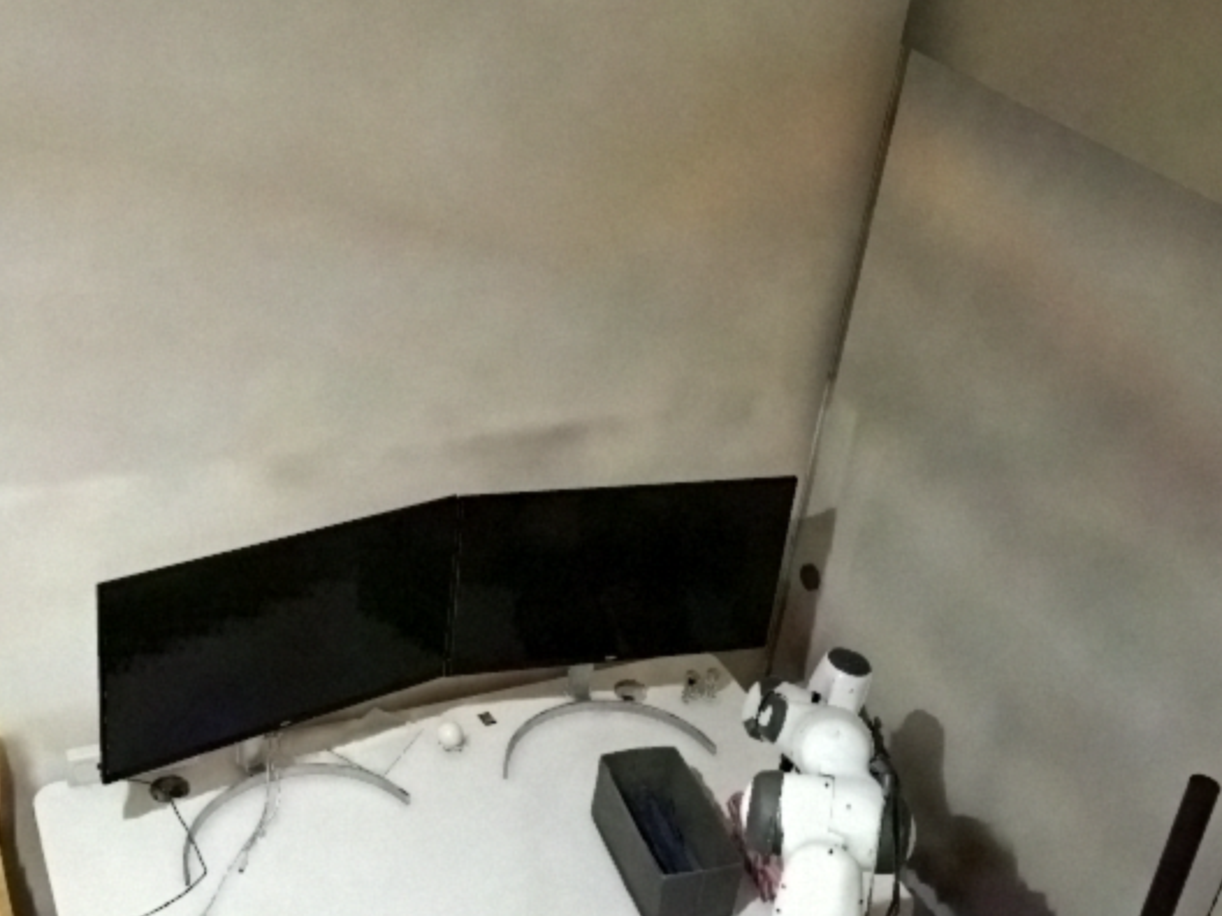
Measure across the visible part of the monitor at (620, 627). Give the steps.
True size ~ 61.1 cm
Endpoints: (445, 638), (769, 619)
Size in the image = sqrt((769 - 445)**2 + (638 - 619)**2) = 325 px
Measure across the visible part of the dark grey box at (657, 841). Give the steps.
True size ~ 19.4 cm
Endpoints: (614, 863), (716, 812)
Size in the image = sqrt((716 - 614)**2 + (863 - 812)**2) = 114 px
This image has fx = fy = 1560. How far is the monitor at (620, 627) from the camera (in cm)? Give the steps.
Depth = focal length * true size / size in the image = 1560 * 61.1 / 325 = 293.3 cm
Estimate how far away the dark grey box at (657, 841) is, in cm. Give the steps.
Depth = focal length * true size / size in the image = 1560 * 19.4 / 114 = 265.5 cm
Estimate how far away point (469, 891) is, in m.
2.55
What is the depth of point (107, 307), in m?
2.32
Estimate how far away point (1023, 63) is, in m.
2.46
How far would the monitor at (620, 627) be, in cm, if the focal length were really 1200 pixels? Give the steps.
Depth = focal length * true size / size in the image = 1200 * 61.1 / 325 = 225.6 cm
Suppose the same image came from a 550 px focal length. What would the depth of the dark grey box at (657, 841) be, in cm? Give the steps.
Depth = focal length * true size / size in the image = 550 * 19.4 / 114 = 93.6 cm
